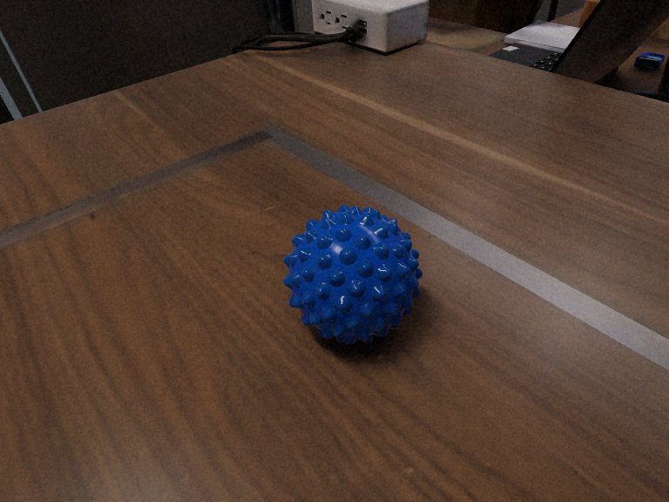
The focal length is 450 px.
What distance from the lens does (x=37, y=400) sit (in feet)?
0.687

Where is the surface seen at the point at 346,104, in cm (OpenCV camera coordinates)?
(1.1, -14.1, 43.3)

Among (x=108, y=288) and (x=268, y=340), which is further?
(x=108, y=288)

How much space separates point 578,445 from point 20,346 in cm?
26.7

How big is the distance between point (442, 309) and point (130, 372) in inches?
6.21

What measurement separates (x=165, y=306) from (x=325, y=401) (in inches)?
4.27

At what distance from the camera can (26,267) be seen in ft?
0.927

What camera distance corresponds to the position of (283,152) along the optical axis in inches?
14.56

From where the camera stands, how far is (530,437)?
18.1 cm

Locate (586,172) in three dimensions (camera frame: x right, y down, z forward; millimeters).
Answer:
(179, -56, 320)

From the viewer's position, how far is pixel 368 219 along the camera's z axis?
0.636 ft

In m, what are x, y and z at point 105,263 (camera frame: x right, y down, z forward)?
(-0.142, 0.008, 0.280)

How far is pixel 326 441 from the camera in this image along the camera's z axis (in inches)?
7.31

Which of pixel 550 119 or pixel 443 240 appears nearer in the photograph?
pixel 443 240

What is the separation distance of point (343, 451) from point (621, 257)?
0.622 ft

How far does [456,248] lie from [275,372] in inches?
5.07

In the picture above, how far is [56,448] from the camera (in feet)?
0.628

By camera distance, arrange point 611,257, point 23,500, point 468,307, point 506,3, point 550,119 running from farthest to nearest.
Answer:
point 506,3 → point 550,119 → point 611,257 → point 468,307 → point 23,500

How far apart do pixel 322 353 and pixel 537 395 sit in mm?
97

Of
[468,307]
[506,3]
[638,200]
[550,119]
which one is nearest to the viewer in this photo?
[468,307]

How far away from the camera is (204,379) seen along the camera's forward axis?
212 mm

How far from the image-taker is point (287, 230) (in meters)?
0.292

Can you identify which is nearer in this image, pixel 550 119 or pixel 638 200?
pixel 638 200
